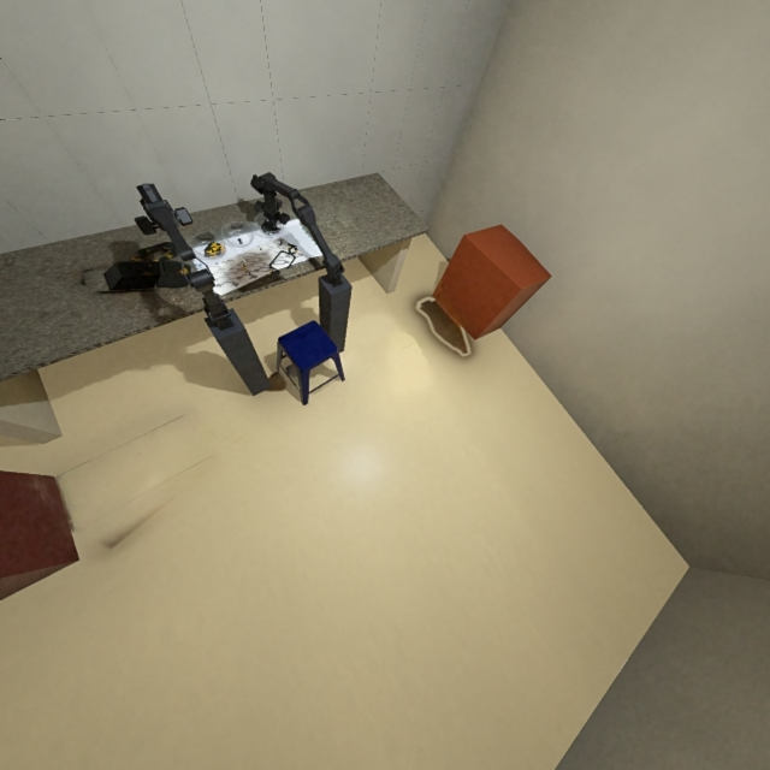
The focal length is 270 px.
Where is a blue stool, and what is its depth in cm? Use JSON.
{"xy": [317, 348], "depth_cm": 169.5}
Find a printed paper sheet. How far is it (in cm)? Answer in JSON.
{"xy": [256, 270], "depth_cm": 147.1}
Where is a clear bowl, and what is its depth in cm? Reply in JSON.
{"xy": [246, 230], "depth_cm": 155.2}
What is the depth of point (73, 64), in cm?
96.2
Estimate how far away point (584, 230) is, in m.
1.782
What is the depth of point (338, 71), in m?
1.418
